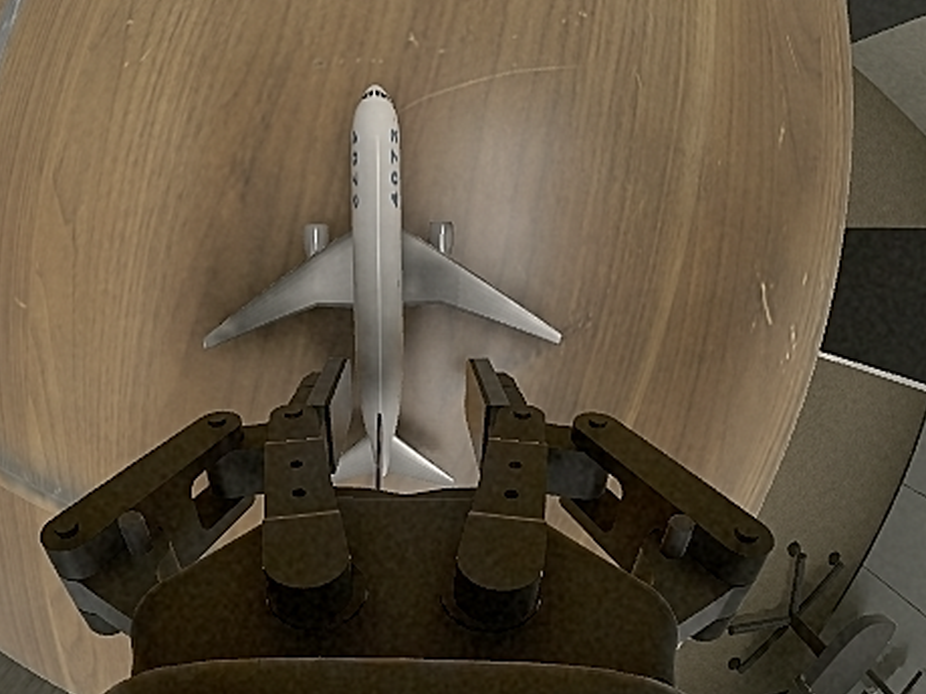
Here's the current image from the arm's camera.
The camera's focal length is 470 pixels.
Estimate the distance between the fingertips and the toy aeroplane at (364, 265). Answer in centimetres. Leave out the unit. 4.4
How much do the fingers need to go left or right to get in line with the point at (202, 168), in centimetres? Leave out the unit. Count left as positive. 8.2
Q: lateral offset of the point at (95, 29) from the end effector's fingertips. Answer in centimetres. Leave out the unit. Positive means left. 14.6
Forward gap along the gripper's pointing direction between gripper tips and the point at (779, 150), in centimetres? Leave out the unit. 4.5
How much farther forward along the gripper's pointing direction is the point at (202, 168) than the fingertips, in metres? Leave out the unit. 0.039
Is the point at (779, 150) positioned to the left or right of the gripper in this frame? right
